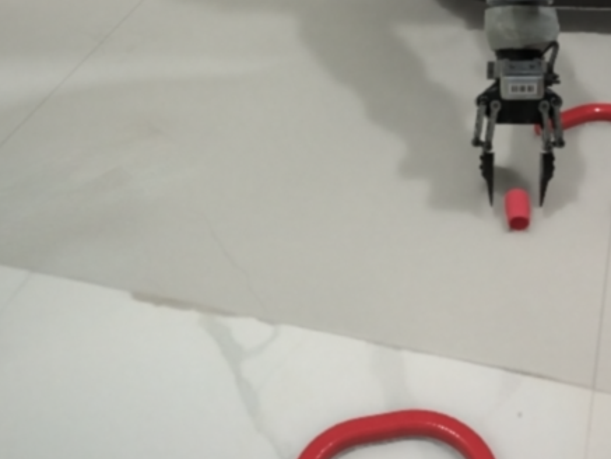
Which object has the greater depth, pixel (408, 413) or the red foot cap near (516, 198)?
red foot cap near (516, 198)
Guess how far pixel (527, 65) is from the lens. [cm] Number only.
86.7
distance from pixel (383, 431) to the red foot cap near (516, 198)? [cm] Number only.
31.8
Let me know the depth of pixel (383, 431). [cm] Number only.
75.5
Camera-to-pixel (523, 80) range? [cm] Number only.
84.5
